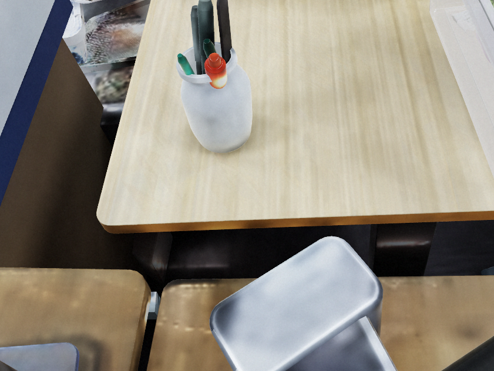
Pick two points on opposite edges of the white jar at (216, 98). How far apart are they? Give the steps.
True span: about 6.8 cm
Edge pixels: (182, 103), (251, 93)
Span in pixels = sqrt((251 - 182)^2 + (103 - 93)^2) = 70 px
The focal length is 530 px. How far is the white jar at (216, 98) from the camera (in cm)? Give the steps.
Depth = focal length * true span / span in pixels = 530 * 6.8 / 70 = 51.5 cm
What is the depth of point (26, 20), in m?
0.911
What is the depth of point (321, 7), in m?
0.695
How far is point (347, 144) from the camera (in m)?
0.546
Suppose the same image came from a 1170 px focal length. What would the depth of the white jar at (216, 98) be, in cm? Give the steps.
Depth = focal length * true span / span in pixels = 1170 * 6.8 / 70 = 113.7 cm
